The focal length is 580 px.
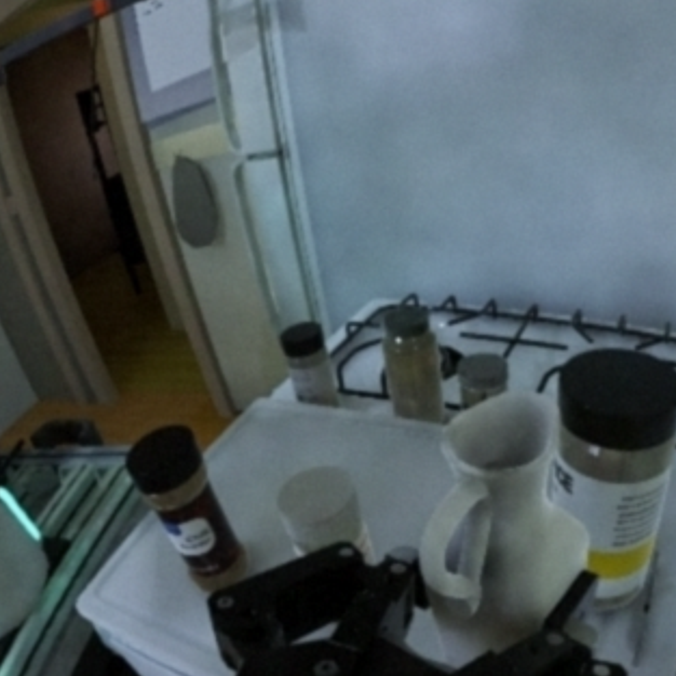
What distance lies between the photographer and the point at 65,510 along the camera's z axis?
67.0 cm

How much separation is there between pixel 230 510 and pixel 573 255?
1.836ft

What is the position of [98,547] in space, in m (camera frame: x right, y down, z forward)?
(-0.293, 0.221, 0.620)

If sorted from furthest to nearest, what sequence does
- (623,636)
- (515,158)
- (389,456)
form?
(515,158) > (389,456) > (623,636)

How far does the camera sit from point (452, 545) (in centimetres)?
17.3

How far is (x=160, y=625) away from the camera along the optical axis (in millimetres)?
377

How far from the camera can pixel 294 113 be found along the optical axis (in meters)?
0.859

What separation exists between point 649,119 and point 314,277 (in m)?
0.573

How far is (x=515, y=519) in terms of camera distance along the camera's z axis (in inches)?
6.16

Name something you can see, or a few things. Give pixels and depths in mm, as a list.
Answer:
- freezer door [262,124]: 892 mm
- chili powder jar [188,523]: 359 mm
- white ceramic jug [487,536]: 157 mm
- herb jar [409,370]: 539 mm
- fridge door [284,240]: 981 mm

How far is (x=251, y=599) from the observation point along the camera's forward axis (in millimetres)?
172

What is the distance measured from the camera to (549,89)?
26.24 inches

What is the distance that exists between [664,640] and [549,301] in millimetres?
590

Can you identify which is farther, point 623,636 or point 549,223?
point 549,223

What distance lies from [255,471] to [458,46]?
57.7 cm

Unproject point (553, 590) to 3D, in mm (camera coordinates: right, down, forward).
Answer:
(67, 79, 160)

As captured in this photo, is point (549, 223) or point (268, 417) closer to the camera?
point (268, 417)

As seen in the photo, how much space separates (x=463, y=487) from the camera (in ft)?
0.484
